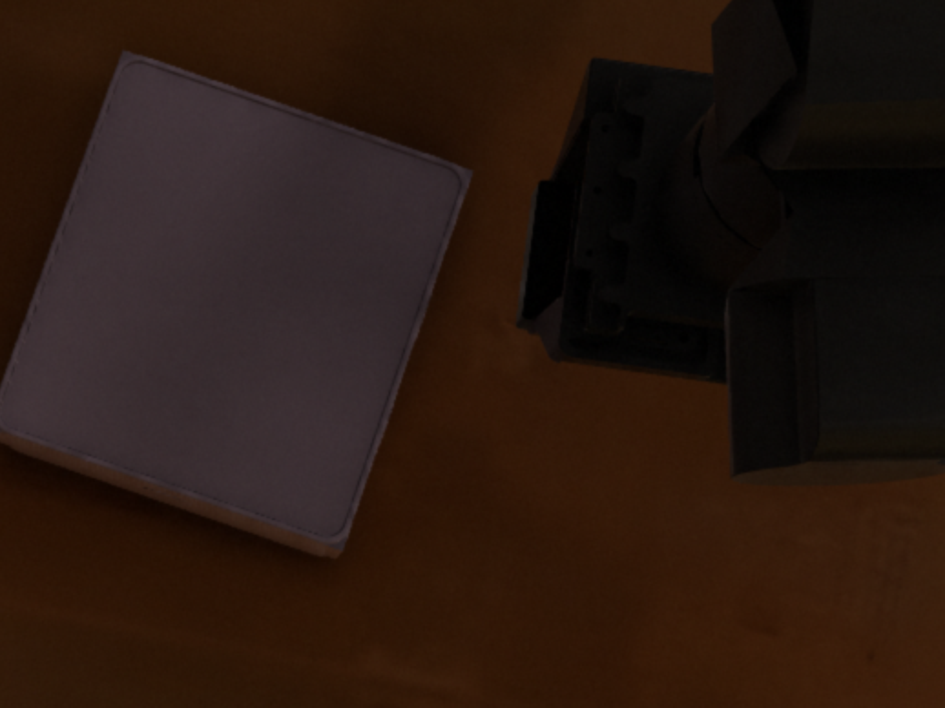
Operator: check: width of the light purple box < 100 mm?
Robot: Nope.
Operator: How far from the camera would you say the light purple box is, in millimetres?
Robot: From the look of it, the light purple box is 766 mm from the camera.
